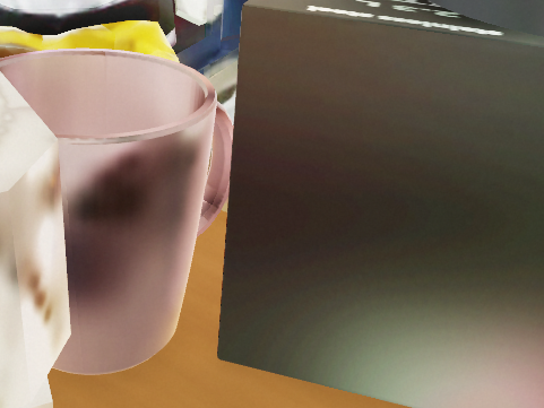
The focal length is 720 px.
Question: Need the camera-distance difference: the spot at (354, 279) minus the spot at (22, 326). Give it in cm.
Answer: Something like 9.1 cm.

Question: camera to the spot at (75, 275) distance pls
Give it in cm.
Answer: Maybe 22.4 cm.

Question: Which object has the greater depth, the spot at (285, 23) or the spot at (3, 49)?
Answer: The spot at (3, 49) is more distant.

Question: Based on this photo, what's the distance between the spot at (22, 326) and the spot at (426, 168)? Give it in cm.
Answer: Around 12.5 cm, point to point.

